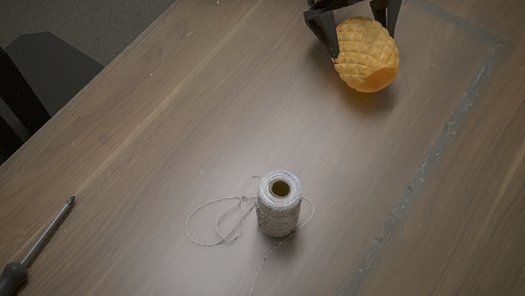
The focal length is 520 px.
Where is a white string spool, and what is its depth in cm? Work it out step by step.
Pixel: (279, 201)
Edge pixels: (255, 200), (300, 206)
Apparent size = √((300 - 255)² + (206 - 200)²) = 45 px
Physical size ≈ 5.3 cm
Distance = focal length × physical size / apparent size = 520 × 5.3 / 45 = 61.2 cm
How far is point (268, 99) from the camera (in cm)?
75.0
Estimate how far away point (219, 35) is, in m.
0.80
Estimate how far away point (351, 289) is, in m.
0.63
